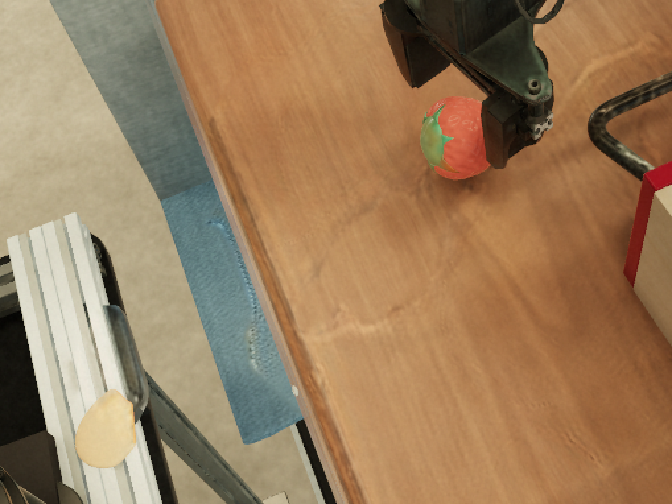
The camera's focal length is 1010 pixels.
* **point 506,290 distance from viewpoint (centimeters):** 46.5
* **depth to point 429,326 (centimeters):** 46.2
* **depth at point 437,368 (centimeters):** 45.2
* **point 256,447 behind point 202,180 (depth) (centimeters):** 39.4
